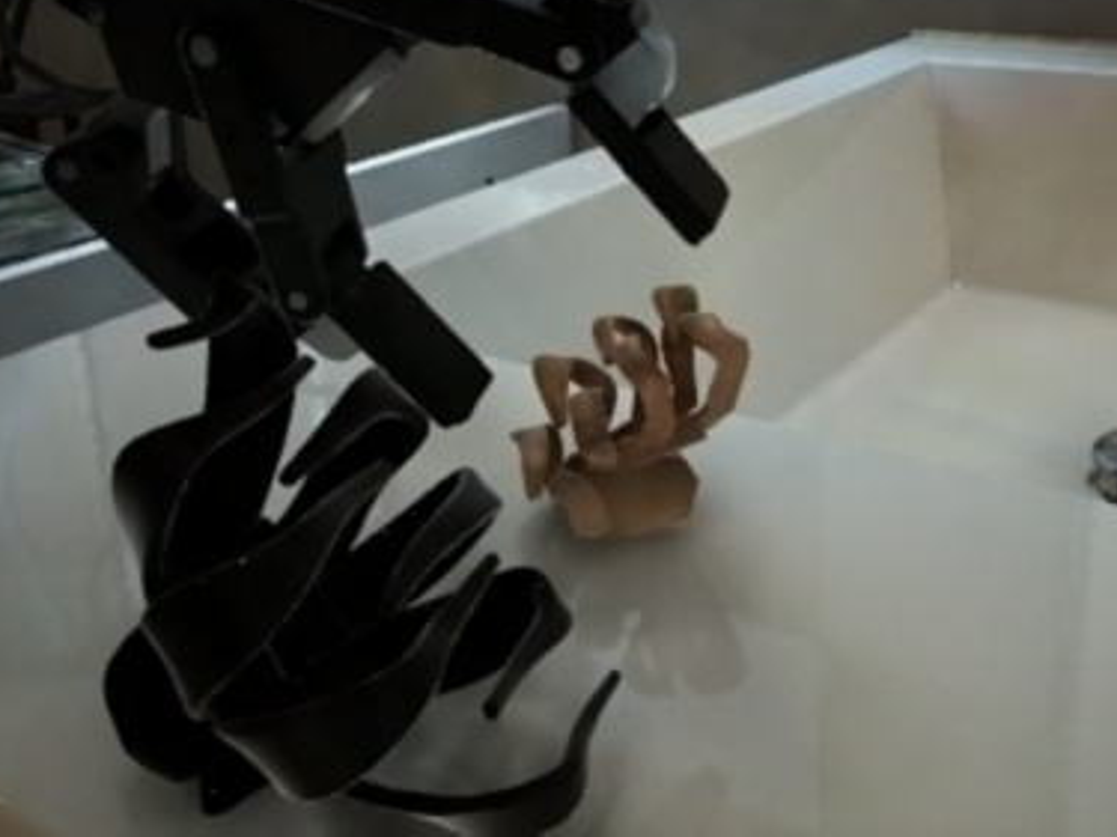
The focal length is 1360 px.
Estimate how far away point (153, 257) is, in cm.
29.8
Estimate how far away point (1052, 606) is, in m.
0.263
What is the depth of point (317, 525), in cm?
19.9
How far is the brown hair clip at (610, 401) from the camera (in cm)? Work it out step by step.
Physical span ≈ 4.3 cm
Edge pixels: (533, 371), (705, 439)
Span in the image = √((705 - 533)² + (439 - 371)²) = 185 px
Depth = focal length × physical span / span in the image = 1360 × 4.3 / 185 = 31.6 cm
